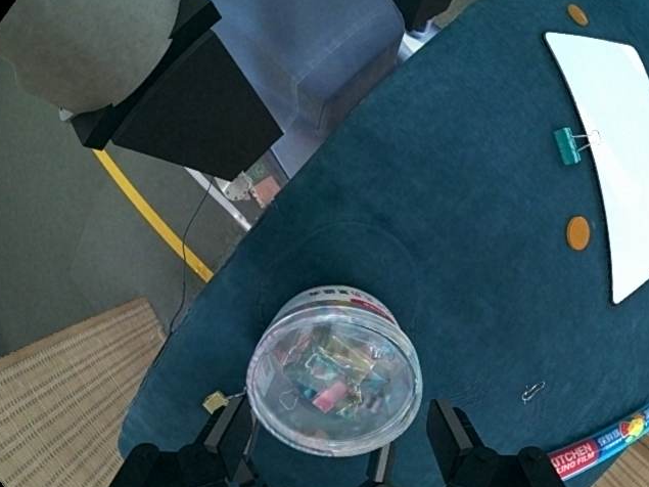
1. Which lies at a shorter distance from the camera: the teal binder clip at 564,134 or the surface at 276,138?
The teal binder clip at 564,134.
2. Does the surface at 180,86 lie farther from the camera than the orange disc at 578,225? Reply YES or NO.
YES.
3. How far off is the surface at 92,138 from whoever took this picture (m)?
Around 0.190 m.
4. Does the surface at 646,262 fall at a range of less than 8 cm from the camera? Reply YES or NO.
NO.
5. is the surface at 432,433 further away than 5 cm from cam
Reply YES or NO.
YES.
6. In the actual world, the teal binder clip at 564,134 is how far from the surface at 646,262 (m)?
Around 0.206 m.
